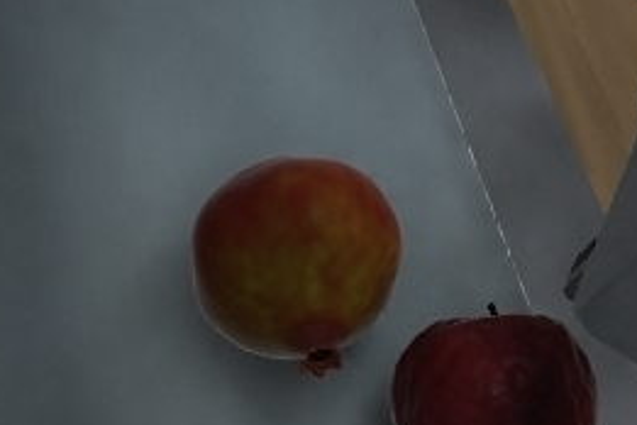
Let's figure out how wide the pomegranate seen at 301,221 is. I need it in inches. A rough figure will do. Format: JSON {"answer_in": 3}
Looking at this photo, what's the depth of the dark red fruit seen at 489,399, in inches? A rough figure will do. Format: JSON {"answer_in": 15}
